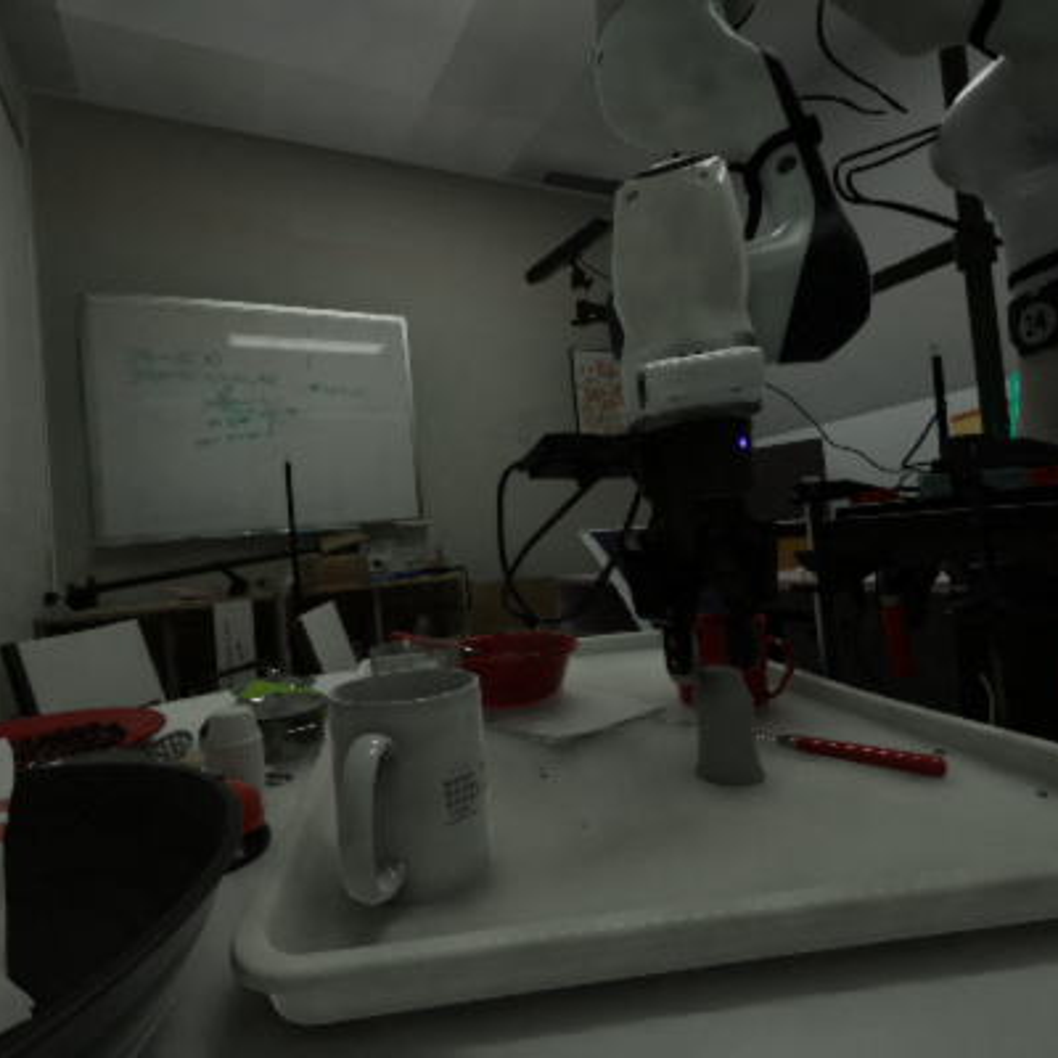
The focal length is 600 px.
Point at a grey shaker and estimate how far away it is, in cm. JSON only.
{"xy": [726, 733], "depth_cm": 39.0}
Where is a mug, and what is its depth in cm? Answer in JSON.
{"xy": [406, 776], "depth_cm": 28.2}
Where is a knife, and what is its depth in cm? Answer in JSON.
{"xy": [834, 749], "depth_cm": 41.3}
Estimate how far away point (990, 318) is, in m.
0.77
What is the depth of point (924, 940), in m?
0.24
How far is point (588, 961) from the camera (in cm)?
22.5
